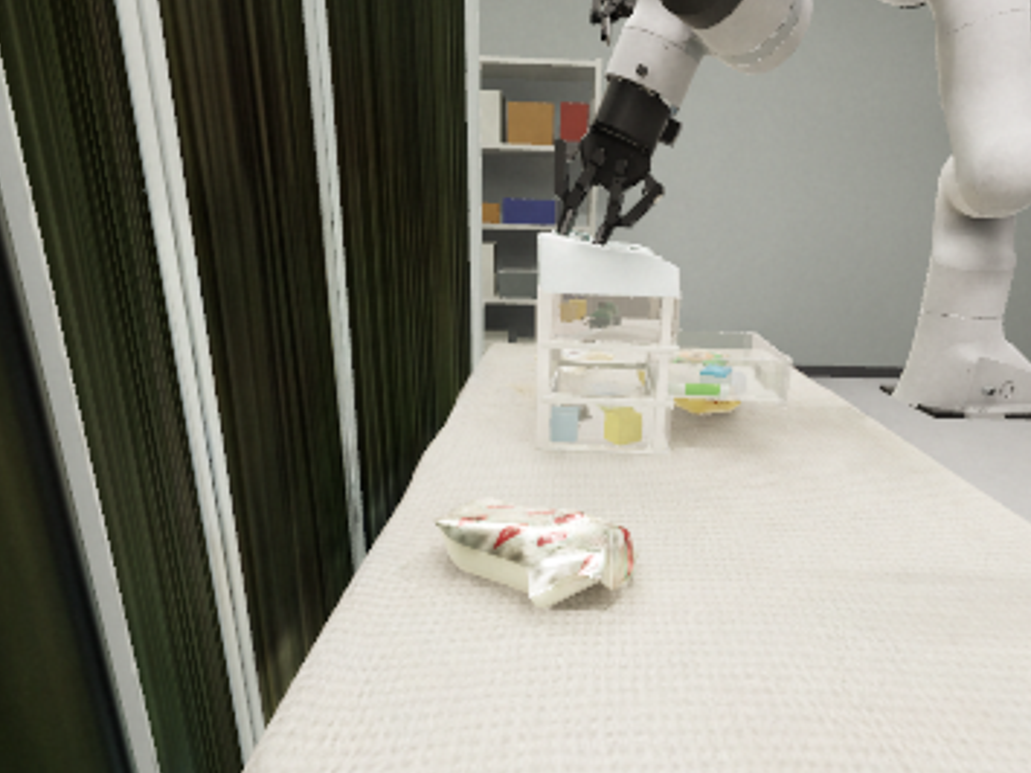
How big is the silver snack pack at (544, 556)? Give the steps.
Physical size ≈ 14.5 cm
Opposite edges: (444, 541), (635, 570)
Size in the image = √((635 − 444)² + (570 − 541)²) = 193 px
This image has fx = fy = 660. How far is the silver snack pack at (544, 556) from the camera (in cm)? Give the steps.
Distance from the camera = focal length × physical size ÷ size in the image = 660 × 14.5 ÷ 193 = 49.6 cm
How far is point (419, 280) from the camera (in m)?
1.528
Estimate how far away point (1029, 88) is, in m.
0.859
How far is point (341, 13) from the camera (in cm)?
115.2
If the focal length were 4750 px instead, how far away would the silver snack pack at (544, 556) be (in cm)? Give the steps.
Distance from the camera = focal length × physical size ÷ size in the image = 4750 × 14.5 ÷ 193 = 356.9 cm
